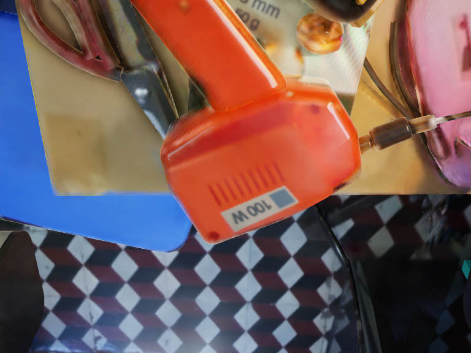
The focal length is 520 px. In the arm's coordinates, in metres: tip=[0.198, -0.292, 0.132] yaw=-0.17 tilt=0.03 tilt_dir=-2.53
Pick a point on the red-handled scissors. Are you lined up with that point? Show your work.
Red-handled scissors: pixel (134, 40)
Where the gripper would land: (250, 11)
Gap right in the image ≈ -0.082 m
Gap up in the image ≈ -0.032 m
Image right, in the arm's axes = (cos(yaw), sin(yaw)) = (cos(-0.17), sin(-0.17)) = (0.986, -0.169)
Image up, in the arm's axes = (-sin(yaw), cos(yaw)) = (0.169, 0.986)
Move = gap right × image right + gap up × image up = -0.082 × (0.986, -0.169) + (-0.032) × (0.169, 0.986) = (-0.086, -0.018) m
Target = tip + move = (0.198, -0.292) + (-0.086, -0.018) = (0.112, -0.310) m
Length of the move = √((-0.086)² + (-0.018)²) = 0.088 m
Lined up (within 0.02 m)? 0.088 ≥ 0.02, so no
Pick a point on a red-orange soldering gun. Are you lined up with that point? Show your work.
Red-orange soldering gun: pixel (254, 166)
Where the gripper would land: (250, 11)
Gap right in the image ≈ 0.003 m
Gap up in the image ≈ -0.072 m
Image right, in the arm's axes = (cos(yaw), sin(yaw)) = (cos(-0.17), sin(-0.17)) = (0.986, -0.169)
Image up, in the arm's axes = (-sin(yaw), cos(yaw)) = (0.169, 0.986)
Move = gap right × image right + gap up × image up = 0.003 × (0.986, -0.169) + (-0.072) × (0.169, 0.986) = (-0.009, -0.071) m
Target = tip + move = (0.198, -0.292) + (-0.009, -0.071) = (0.189, -0.363) m
Length of the move = √((-0.009)² + (-0.071)²) = 0.072 m
Lined up (within 0.02 m)? 0.072 ≥ 0.02, so no
